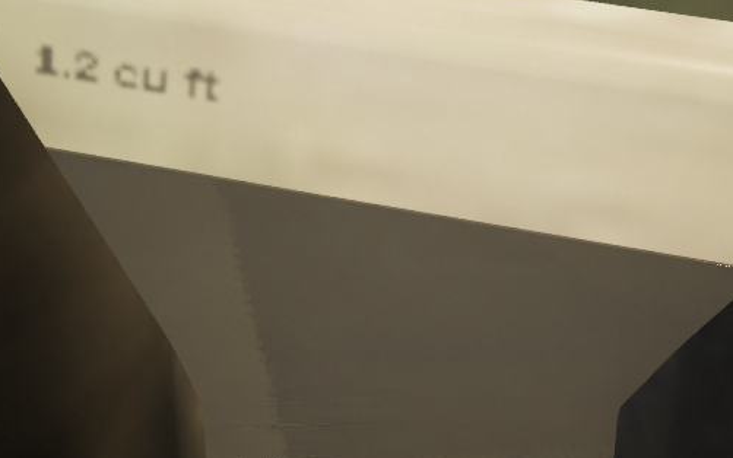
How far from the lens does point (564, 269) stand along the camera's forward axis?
171mm

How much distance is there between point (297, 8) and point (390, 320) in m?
0.056

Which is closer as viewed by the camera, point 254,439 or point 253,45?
point 253,45

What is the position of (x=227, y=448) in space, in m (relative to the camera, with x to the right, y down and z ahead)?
(-0.027, 0.042, 0.197)

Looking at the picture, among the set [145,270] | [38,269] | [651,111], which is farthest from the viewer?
[145,270]

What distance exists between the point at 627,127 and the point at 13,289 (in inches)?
5.16

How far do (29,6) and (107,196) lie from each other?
0.113ft

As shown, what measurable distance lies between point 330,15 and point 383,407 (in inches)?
2.84

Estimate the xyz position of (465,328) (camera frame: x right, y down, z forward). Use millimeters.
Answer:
(17, 17, 178)

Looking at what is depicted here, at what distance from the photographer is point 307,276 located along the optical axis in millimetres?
178

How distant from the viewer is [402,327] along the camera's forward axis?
180 millimetres

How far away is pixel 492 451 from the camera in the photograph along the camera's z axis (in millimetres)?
188

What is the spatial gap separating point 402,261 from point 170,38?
0.054 m

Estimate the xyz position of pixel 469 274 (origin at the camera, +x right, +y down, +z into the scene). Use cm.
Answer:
(1.7, 0.8, 17.4)

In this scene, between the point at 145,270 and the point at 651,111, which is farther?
the point at 145,270

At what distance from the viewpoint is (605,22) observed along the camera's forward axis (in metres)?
0.165

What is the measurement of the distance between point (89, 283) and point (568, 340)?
133 mm

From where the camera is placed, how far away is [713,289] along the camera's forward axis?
170 mm

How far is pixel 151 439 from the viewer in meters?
0.069

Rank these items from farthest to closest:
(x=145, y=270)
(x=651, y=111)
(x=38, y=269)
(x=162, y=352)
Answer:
1. (x=145, y=270)
2. (x=651, y=111)
3. (x=162, y=352)
4. (x=38, y=269)

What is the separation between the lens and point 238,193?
174mm

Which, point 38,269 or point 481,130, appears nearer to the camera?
point 38,269

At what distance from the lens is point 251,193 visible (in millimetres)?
173
